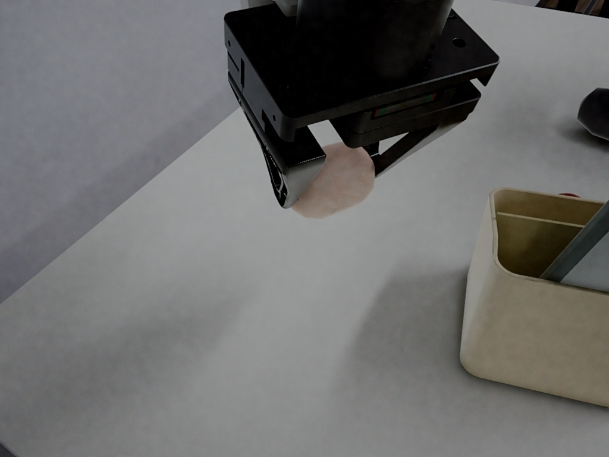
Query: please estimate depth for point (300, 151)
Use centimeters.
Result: ~20.0 cm
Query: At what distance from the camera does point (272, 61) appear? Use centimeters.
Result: ~18.6 cm
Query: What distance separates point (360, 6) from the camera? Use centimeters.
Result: ~16.0 cm
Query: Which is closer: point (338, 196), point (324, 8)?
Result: Point (324, 8)
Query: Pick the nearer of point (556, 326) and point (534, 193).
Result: Point (556, 326)
